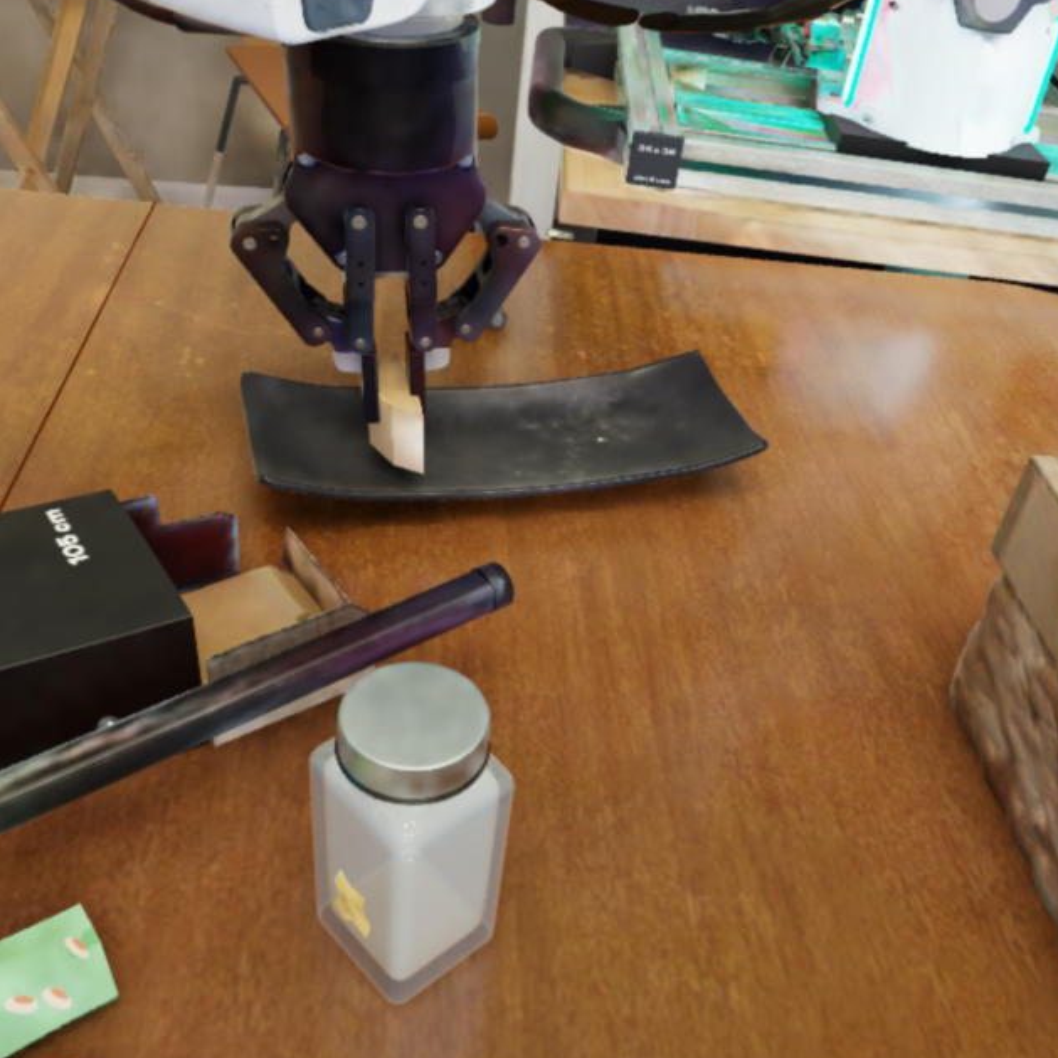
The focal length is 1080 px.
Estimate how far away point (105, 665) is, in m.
0.357
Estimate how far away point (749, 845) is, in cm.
40.9
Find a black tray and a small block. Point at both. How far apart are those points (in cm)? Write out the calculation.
Black tray: pixel (323, 448), depth ≈ 53.6 cm
Small block: pixel (401, 443), depth ≈ 51.7 cm
Gap in the image plane ≈ 4.2 cm
Depth gap = 53.6 - 51.7 = 1.9 cm
Straight-line distance = √(gap in the image plane² + depth gap²) = √(4.2² + 1.9²) = 4.6 cm
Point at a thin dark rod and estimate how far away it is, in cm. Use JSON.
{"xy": [148, 734], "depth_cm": 34.3}
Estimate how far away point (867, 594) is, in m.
0.535
